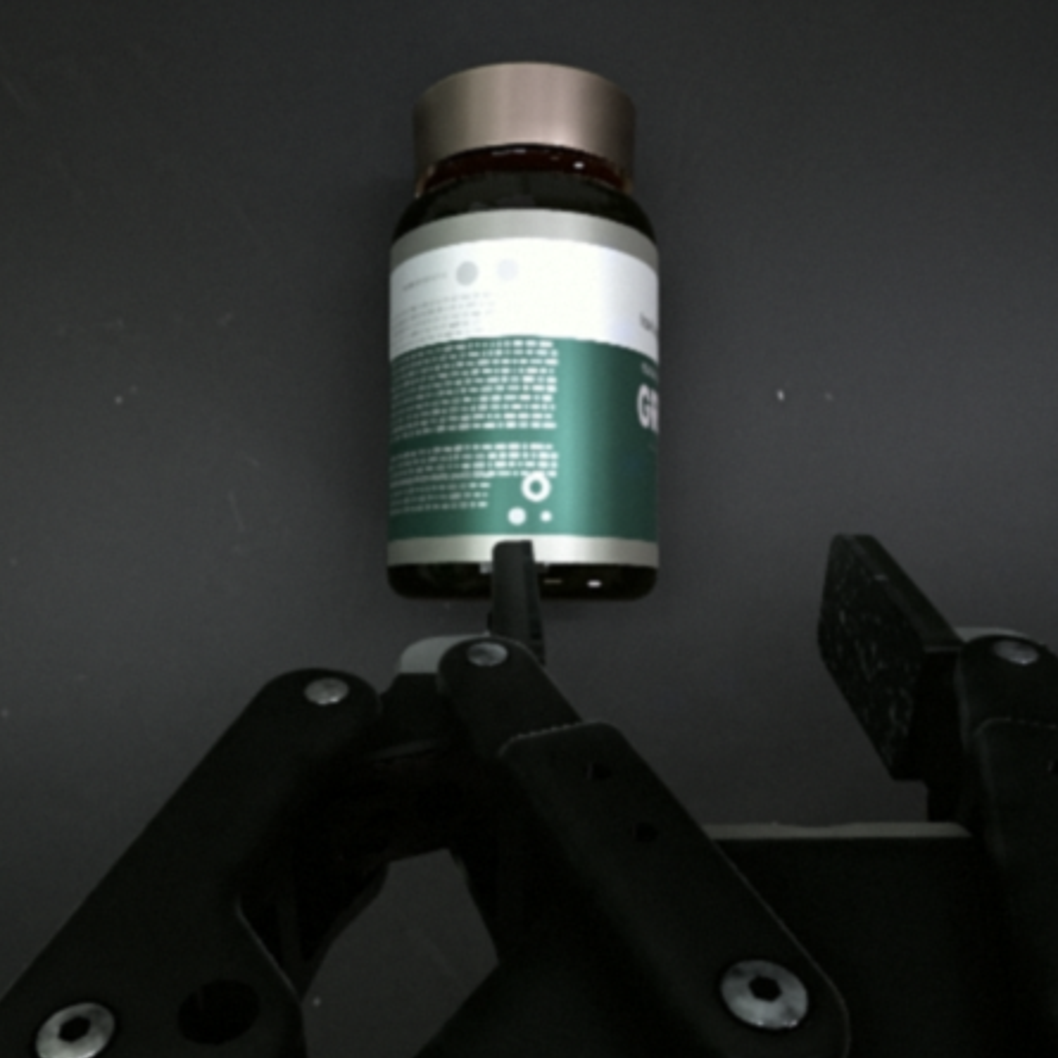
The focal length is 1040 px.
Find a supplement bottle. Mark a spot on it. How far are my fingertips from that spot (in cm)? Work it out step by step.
Where the fingertips would meet: at (675, 583), depth: about 17.1 cm
Supplement bottle: at (555, 424), depth: about 21.5 cm
Forward = object depth - fingertip depth = 21.5 - 17.1 = 4.4 cm
Right of the fingertips: about -1.7 cm
Down from the fingertips: about -3.2 cm
Straight-line distance = sqrt(forward^2 + right^2 + down^2) = sqrt(4.4^2 + (-1.7)^2 + (-3.2)^2) = 5.7 cm
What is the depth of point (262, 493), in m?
0.276
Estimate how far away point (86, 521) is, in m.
0.275
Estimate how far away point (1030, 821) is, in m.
0.089
